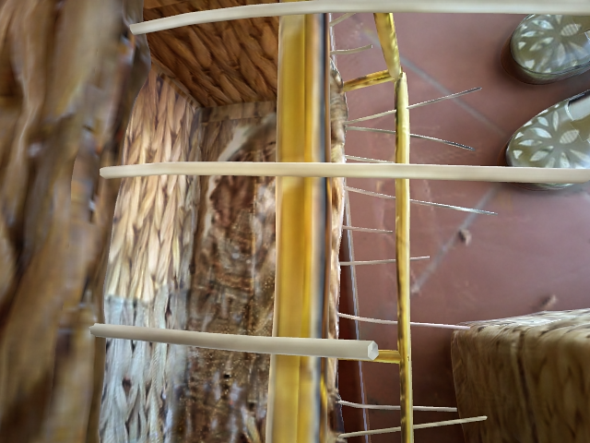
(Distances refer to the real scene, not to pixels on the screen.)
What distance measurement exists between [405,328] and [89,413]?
246 millimetres

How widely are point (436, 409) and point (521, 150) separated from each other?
1.037 feet

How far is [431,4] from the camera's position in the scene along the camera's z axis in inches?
2.65

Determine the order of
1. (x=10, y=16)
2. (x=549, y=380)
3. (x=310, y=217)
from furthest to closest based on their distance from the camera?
(x=549, y=380) > (x=10, y=16) > (x=310, y=217)

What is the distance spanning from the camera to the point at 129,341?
0.279 meters

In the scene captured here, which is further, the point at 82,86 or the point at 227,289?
the point at 227,289

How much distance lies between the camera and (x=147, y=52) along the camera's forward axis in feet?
0.310

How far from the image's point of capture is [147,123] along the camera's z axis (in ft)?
0.994

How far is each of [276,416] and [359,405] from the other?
0.840 feet

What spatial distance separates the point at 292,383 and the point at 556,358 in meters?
0.287

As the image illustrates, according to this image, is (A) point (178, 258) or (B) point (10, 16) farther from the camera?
(A) point (178, 258)

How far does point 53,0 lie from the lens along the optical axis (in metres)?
0.091

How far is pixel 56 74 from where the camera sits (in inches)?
3.45

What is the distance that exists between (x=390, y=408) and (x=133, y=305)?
0.593ft

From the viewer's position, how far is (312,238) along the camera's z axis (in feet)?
0.230

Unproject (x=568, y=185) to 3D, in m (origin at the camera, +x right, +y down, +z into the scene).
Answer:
(0.305, -0.040, 0.504)

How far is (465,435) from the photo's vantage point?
0.454 meters

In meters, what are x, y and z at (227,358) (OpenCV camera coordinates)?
(-0.048, 0.098, 0.322)

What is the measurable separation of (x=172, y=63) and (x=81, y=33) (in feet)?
0.780

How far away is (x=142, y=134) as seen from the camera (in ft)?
0.974

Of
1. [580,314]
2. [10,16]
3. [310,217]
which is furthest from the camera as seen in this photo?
[580,314]

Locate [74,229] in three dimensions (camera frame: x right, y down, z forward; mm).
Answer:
(-39, 1, 79)

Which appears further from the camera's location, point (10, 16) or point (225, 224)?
point (225, 224)
